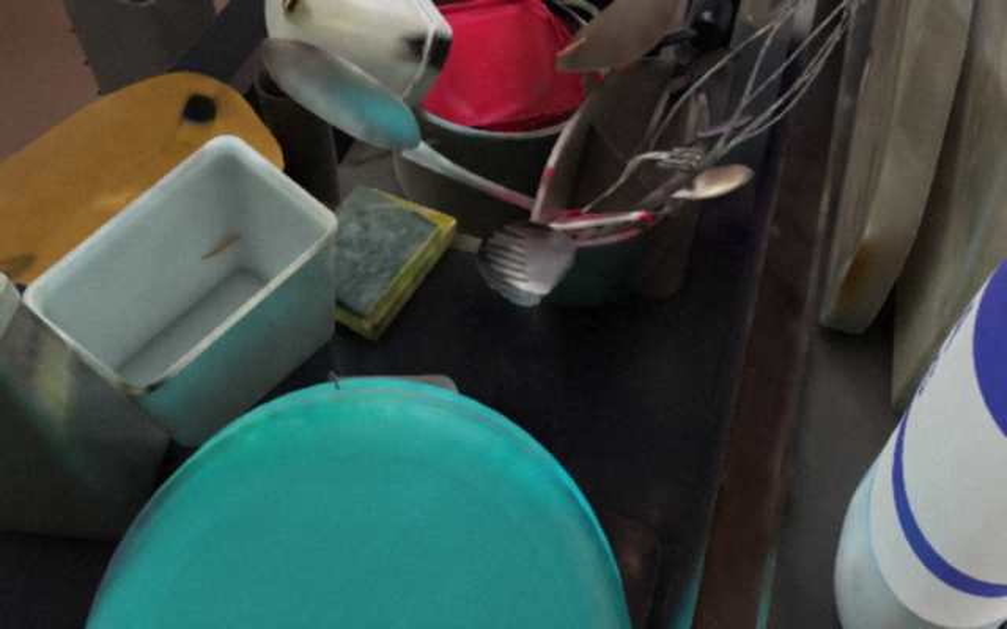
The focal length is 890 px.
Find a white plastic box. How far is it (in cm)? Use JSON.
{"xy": [137, 310], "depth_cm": 60.1}
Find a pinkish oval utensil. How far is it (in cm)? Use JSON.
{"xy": [592, 47], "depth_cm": 60.9}
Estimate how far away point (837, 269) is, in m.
0.34
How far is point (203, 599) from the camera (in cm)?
33.6
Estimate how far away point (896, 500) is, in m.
0.23
